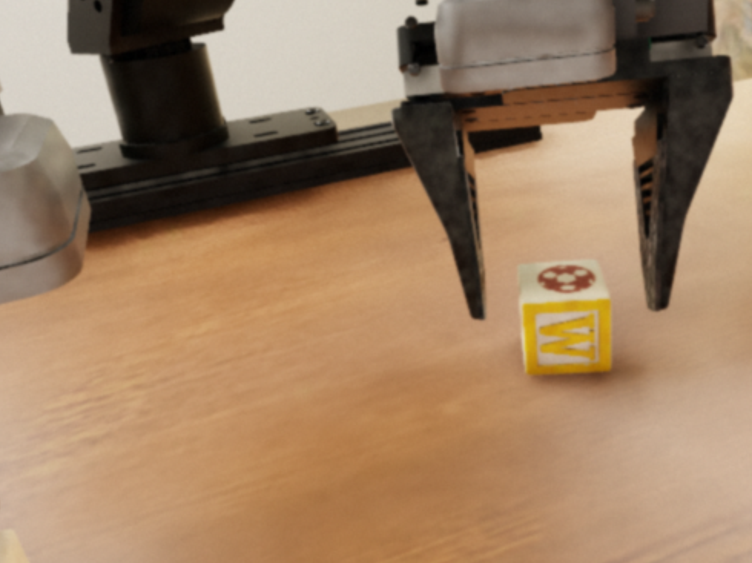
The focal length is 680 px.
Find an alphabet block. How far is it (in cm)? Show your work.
Pixel: (579, 341)
Opposite edges: (562, 261), (569, 372)
Size in pixels = √((569 - 562)² + (372 - 261)²) = 111 px
True size ≈ 4.1 cm
Distance = focal length × true size / size in pixels = 680 × 4.1 / 111 = 25.1 cm
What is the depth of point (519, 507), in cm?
18.9
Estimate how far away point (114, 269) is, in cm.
36.3
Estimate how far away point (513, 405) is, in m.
0.228
